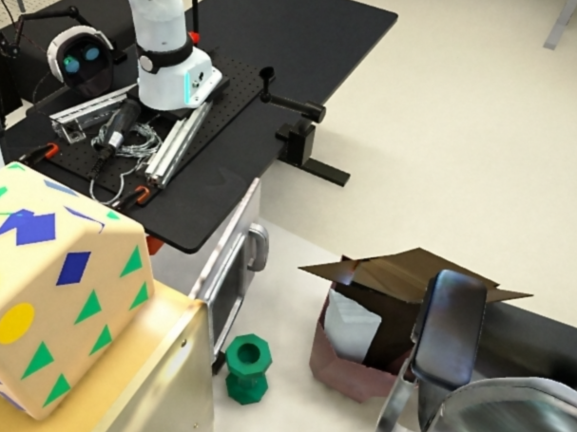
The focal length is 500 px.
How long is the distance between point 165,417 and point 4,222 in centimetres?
31.4

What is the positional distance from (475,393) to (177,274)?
1.286 metres

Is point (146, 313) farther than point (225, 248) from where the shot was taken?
No

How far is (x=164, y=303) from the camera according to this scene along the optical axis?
1.811 ft

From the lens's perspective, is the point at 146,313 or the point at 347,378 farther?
the point at 347,378

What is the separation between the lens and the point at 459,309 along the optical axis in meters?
0.885

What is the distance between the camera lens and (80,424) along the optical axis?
0.451m

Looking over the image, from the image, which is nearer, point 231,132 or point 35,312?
point 35,312

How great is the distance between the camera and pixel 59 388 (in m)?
0.445

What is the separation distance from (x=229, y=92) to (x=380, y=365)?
35.25 inches

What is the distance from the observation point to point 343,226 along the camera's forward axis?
2035mm

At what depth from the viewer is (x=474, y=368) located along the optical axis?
1.109m

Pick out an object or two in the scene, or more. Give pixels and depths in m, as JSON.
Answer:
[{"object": "headset", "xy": [85, 50], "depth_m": 1.254}, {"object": "big cube block", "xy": [26, 286], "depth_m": 0.352}, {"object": "grey cable", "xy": [137, 153], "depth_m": 1.126}]

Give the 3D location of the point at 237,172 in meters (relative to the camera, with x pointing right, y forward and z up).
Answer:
(-0.121, 1.155, 0.099)

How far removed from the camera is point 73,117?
115.9 centimetres

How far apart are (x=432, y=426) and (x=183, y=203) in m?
0.656

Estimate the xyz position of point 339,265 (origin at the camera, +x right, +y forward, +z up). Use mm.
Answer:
(122, 1206, -122)

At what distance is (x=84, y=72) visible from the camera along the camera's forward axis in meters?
1.269
